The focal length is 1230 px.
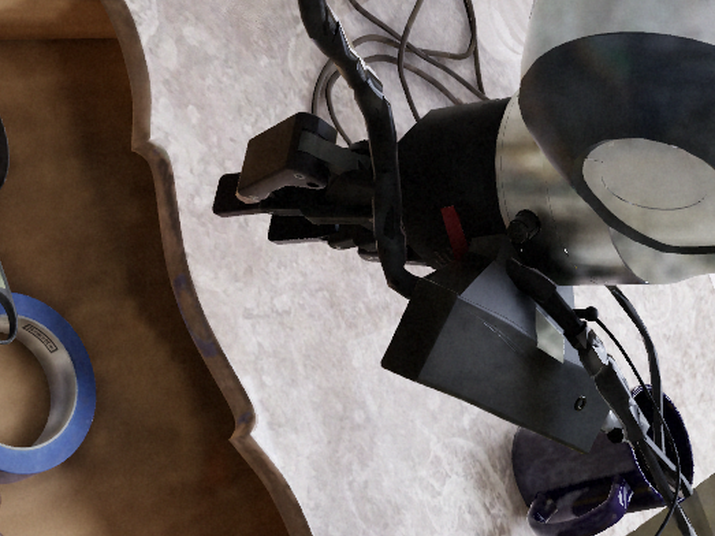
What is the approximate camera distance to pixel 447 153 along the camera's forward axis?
51.2 centimetres

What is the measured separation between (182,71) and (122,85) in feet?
0.398

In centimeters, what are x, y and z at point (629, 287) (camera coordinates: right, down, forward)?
(23.5, 1.7, 107.7)

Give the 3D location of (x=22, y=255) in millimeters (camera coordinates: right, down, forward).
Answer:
(-207, -8, 750)

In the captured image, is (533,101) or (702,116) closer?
(702,116)

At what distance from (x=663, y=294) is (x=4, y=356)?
0.629 m

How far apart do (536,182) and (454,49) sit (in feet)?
1.751

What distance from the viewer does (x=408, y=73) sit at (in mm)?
930

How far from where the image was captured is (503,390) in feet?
1.623

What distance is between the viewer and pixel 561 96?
368mm

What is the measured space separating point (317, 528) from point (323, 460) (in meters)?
0.042

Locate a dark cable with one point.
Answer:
(473, 48)

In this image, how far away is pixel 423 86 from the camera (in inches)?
36.99

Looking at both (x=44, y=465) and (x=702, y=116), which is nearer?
(x=702, y=116)

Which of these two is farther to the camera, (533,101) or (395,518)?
(395,518)

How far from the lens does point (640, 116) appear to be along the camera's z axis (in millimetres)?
356

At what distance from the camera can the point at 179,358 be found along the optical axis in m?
0.817

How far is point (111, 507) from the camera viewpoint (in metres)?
0.740
